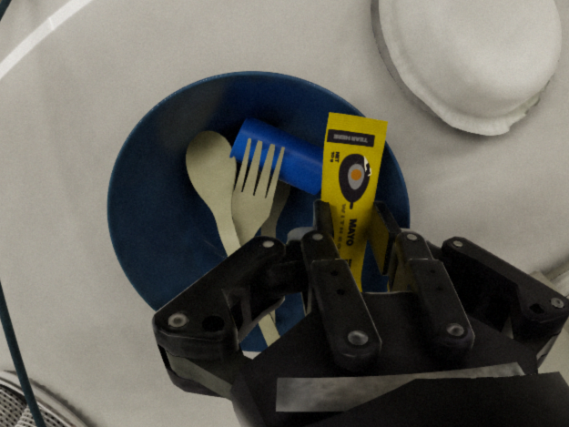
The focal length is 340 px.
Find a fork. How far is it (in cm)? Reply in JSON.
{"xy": [254, 207], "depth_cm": 20.1}
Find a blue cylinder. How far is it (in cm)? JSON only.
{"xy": [309, 165], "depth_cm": 20.1}
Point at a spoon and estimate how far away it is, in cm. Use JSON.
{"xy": [208, 169], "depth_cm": 21.3}
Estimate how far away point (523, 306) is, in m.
0.086
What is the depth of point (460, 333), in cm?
7.3
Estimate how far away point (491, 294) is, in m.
0.107
